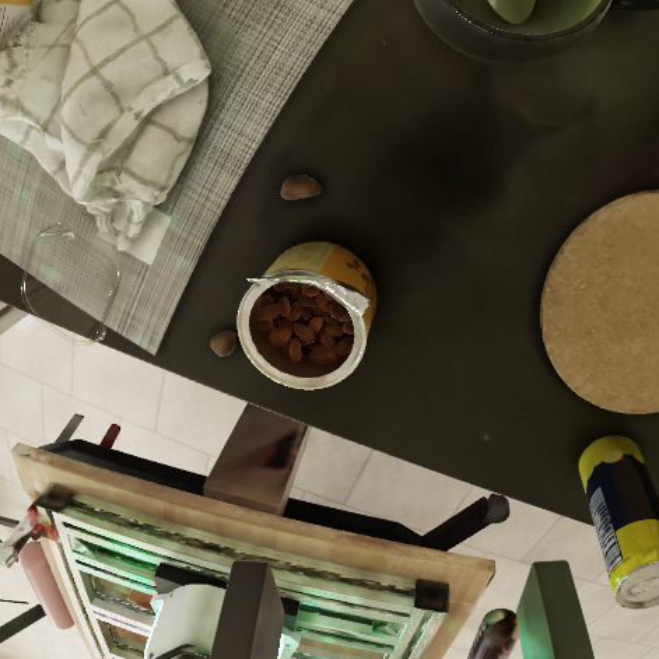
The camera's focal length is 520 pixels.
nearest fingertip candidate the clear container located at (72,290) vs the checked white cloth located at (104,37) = The checked white cloth
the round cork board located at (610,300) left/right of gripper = Right
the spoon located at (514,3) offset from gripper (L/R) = Right: 69 mm
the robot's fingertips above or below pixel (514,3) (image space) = Below
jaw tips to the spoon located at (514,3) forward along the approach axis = 270 mm
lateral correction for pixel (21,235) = Left: 325 mm
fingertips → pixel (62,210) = 409 mm
